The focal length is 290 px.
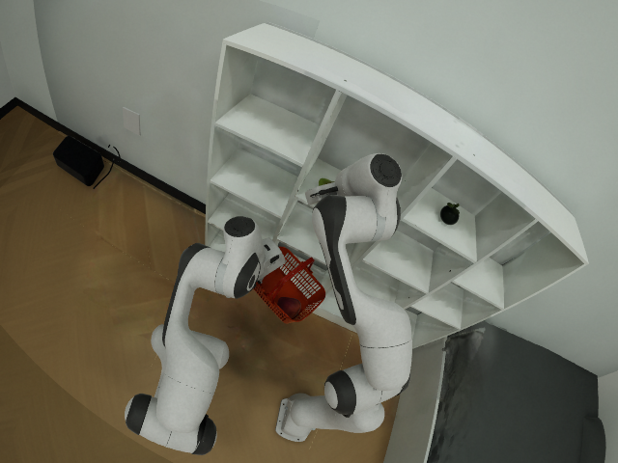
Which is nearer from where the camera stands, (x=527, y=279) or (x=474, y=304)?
(x=527, y=279)

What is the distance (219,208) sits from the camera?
1.136 meters

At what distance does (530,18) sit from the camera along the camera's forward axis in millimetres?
404

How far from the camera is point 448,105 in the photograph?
667mm

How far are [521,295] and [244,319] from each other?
113.0 cm

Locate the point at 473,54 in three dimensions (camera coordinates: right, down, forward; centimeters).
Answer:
(40.0, -43.0, 53.9)

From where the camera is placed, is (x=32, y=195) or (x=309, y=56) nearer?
(x=309, y=56)

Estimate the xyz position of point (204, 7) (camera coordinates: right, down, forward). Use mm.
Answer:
(-314, -673, 654)

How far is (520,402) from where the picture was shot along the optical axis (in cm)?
105.8

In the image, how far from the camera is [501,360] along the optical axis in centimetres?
116.7

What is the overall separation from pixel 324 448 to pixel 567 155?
142.3 centimetres

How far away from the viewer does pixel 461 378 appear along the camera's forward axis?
1062 mm

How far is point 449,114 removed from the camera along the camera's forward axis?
656 millimetres

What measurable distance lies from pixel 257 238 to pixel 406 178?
0.480 meters

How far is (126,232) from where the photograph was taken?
1.273m

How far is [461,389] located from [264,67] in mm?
1452

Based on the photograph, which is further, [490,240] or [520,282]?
[520,282]
